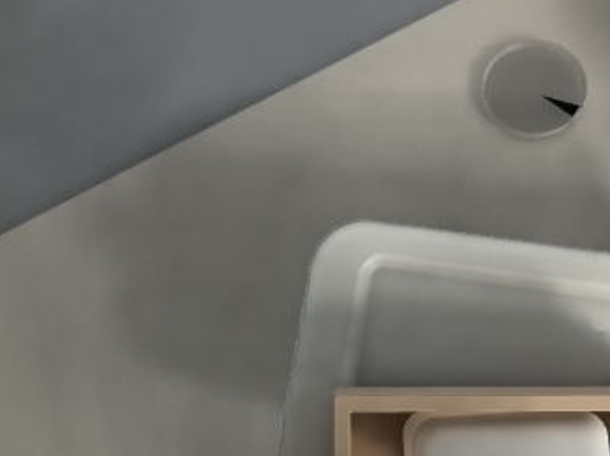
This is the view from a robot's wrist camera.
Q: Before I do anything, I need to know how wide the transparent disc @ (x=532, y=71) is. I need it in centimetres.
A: 8 centimeters
